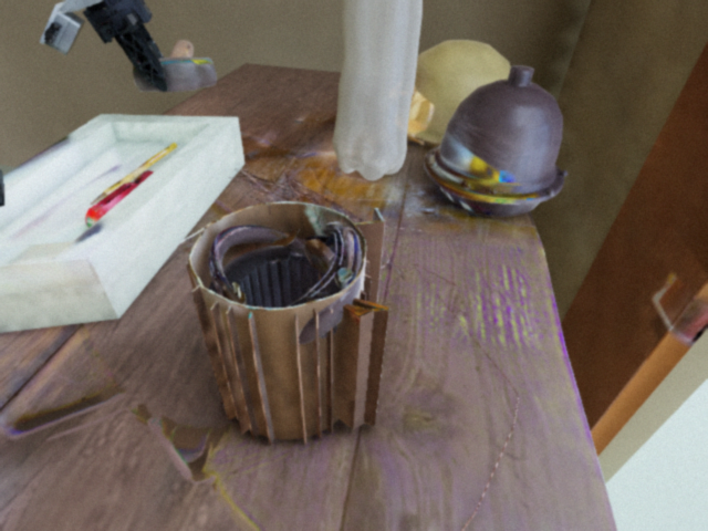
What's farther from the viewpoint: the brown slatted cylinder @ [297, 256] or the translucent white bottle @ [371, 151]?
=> the translucent white bottle
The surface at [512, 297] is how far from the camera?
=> 440mm
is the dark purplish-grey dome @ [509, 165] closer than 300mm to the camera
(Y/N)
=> N
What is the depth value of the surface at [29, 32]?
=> 1783mm
